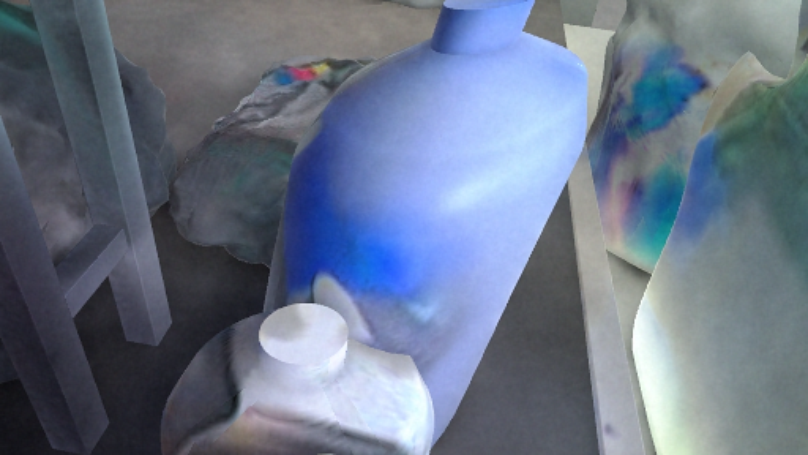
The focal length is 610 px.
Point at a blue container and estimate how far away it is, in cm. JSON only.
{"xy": [466, 180], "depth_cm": 39.9}
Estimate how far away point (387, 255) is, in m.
0.405
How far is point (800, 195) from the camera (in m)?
0.514
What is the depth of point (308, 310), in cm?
43.6
